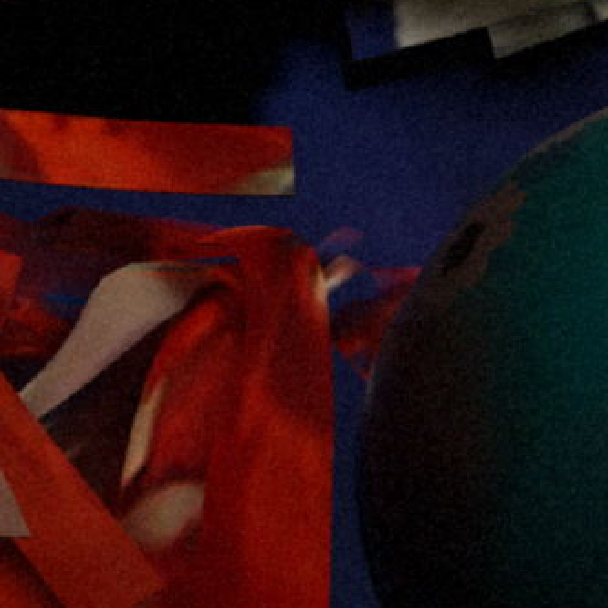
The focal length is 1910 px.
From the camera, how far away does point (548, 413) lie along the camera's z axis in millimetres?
319

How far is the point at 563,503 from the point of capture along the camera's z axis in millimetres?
315

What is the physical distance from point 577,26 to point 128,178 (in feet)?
0.384

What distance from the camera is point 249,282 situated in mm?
356

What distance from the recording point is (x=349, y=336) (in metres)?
0.383

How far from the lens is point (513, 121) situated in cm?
41.7

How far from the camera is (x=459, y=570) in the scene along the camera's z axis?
1.083 ft

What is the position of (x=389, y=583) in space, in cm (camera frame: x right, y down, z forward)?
(1.6, 5.2, 35.1)

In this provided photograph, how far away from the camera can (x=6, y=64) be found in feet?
1.346

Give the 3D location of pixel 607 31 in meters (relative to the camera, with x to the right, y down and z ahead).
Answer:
(0.069, -0.062, 0.433)

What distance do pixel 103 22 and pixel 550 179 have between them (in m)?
0.122

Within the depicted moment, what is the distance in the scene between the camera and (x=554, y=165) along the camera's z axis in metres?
0.347

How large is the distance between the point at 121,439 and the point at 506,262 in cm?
8.1

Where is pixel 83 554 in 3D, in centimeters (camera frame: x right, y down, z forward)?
(-3.7, 4.2, 32.1)

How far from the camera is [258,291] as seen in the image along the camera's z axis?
1.165 ft
